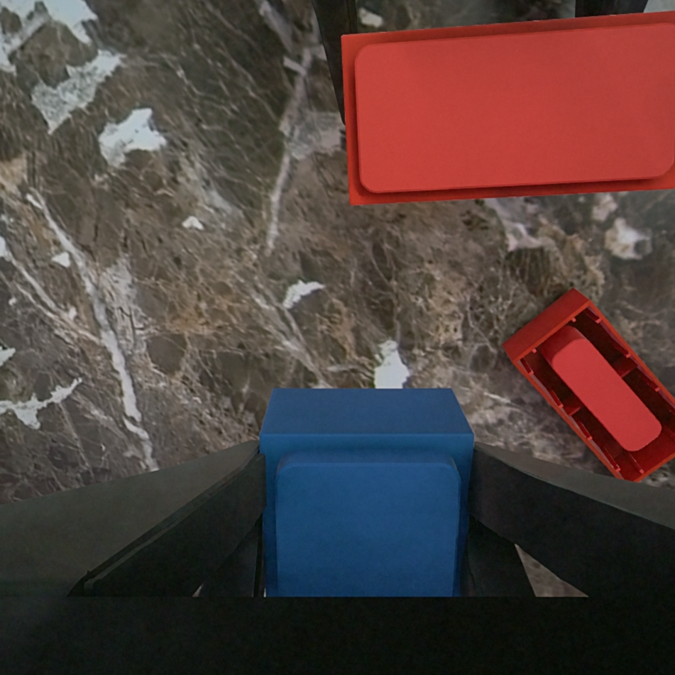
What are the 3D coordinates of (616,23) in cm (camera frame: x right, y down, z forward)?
(5.1, -5.7, 11.6)

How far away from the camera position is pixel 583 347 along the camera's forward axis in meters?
0.21

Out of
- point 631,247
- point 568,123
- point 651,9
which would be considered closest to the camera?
point 568,123

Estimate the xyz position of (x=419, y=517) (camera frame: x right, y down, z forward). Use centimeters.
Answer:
(1.2, 2.6, 9.2)

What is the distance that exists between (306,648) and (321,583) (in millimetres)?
72

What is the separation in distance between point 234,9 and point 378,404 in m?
0.16

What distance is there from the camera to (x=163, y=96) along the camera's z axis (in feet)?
0.71

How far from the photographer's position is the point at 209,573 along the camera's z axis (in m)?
0.06

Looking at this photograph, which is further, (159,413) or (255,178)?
(159,413)

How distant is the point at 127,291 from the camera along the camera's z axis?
0.24 meters

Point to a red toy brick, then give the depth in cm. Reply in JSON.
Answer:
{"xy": [527, 94], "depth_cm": 11.6}

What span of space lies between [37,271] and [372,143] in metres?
0.17

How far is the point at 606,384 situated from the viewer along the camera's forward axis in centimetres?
21.3

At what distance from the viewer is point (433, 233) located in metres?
0.22

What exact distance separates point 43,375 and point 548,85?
8.49 inches

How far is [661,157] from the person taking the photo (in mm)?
118

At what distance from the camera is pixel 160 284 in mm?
237

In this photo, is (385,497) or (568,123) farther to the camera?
(568,123)
